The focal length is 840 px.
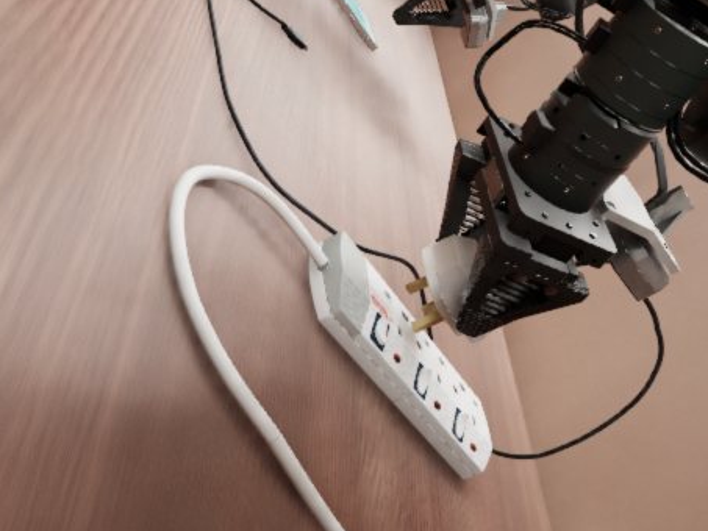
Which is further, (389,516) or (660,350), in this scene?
(660,350)

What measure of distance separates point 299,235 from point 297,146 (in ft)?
0.44

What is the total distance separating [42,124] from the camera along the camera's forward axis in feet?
1.09

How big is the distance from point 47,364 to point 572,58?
3.810 ft

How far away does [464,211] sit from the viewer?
1.794 feet

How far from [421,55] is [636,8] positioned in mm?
983

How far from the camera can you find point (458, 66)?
58.05 inches

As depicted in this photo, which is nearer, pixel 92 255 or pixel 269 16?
pixel 92 255

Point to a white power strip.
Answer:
(360, 333)

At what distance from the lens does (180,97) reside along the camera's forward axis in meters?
0.46

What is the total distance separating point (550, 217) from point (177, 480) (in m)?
0.25

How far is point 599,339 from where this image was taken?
0.90 meters

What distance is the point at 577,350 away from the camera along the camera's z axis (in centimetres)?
90.0

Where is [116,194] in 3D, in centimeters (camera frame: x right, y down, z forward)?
(-10.3, -3.1, 35.9)

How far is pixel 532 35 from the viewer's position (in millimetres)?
1411

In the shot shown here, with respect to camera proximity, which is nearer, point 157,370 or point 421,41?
point 157,370

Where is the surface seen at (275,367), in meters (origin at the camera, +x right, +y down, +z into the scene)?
(-0.039, 0.052, 0.422)

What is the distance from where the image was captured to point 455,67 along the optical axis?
1.48m
